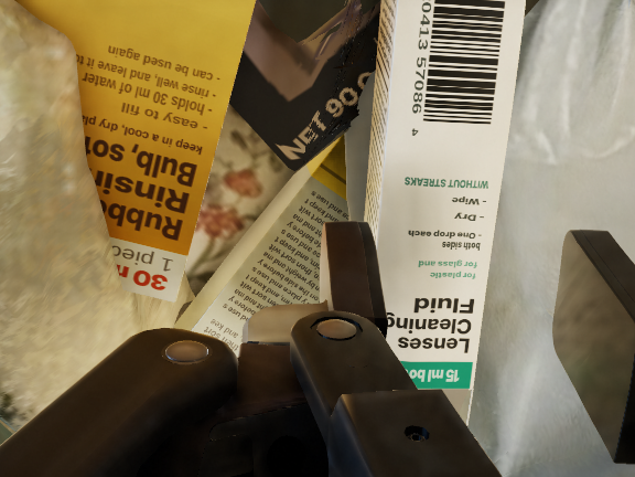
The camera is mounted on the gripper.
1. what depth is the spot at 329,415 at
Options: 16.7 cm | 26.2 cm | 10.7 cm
10.7 cm
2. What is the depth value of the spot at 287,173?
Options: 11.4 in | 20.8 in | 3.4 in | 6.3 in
11.4 in
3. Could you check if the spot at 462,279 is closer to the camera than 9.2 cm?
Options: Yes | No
No
